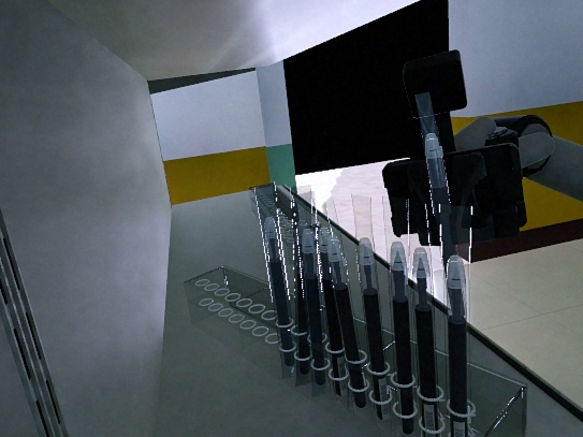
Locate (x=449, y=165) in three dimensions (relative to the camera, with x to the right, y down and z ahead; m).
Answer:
(0.119, -0.040, 0.326)

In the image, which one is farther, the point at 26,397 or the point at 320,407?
the point at 320,407

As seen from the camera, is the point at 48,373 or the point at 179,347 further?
the point at 179,347

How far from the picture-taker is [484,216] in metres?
0.318

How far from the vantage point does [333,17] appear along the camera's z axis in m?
0.400

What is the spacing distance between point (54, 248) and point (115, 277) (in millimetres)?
107

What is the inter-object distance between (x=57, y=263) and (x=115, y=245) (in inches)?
4.75

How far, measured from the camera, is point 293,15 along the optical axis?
0.358 meters

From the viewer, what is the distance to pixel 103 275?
24.0cm

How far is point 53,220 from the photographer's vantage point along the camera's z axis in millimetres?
171

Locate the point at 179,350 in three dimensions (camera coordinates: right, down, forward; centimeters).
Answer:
(-10.7, 12.6, 41.1)

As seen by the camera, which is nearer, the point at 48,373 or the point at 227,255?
the point at 48,373

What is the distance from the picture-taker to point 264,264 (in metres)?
0.583

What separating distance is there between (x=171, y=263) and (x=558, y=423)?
1.656 feet

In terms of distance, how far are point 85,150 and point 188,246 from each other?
0.466 m

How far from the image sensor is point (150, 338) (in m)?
0.369

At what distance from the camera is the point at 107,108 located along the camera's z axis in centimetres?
34.8

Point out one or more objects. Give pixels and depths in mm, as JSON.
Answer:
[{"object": "black pen", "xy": [422, 281], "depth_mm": 222}]
